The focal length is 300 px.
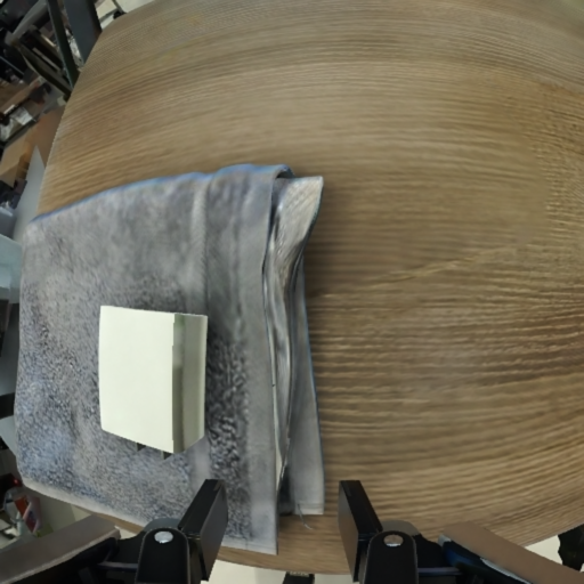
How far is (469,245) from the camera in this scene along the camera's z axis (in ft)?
0.384

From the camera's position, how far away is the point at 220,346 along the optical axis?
4.38 inches

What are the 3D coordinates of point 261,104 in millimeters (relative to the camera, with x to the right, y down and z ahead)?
(-16, -101, 141)

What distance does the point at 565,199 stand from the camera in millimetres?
109

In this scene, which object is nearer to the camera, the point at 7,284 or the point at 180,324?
the point at 180,324

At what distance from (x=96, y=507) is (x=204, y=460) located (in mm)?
85

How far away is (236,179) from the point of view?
0.106 meters

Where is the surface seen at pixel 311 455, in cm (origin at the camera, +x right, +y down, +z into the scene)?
(0.9, 7.0, 11.7)

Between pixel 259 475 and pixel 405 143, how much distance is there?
0.523 ft

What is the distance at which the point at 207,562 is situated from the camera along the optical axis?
0.201 feet

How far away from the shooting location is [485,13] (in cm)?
12.4

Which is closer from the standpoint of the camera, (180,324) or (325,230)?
(180,324)

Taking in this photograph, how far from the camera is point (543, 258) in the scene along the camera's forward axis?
0.110 metres

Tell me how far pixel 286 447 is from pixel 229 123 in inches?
6.26

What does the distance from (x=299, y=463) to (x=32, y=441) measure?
6.03 inches

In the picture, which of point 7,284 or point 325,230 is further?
point 7,284

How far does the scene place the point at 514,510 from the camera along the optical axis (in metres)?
0.098
